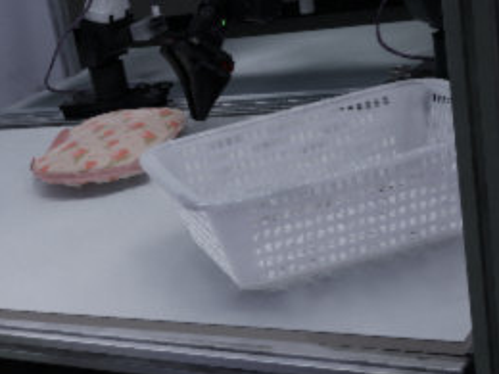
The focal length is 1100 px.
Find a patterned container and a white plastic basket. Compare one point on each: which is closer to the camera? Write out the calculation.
Patterned container: pixel (87, 158), depth ≈ 149.7 cm
White plastic basket: pixel (223, 221), depth ≈ 102.0 cm
Comparison: 102.0 < 149.7
Closer to the camera: white plastic basket
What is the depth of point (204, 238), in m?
1.138
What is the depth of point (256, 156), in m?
1.241
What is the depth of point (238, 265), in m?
1.049
